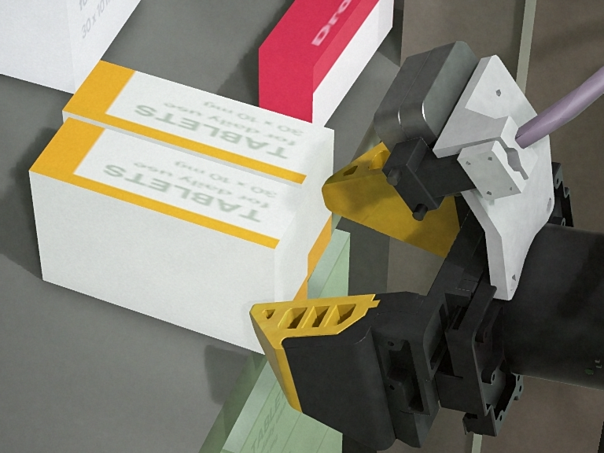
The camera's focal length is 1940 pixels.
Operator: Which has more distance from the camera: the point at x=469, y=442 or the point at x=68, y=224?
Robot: The point at x=469, y=442.
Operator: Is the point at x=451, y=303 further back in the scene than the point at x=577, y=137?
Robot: No.
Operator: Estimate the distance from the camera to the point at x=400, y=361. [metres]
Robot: Approx. 0.698 meters.
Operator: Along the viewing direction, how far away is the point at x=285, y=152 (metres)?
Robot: Approx. 0.762 meters.
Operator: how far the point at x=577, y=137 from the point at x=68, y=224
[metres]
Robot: Approx. 0.231 meters.
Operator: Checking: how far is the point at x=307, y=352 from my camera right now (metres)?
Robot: Approx. 0.696 meters.
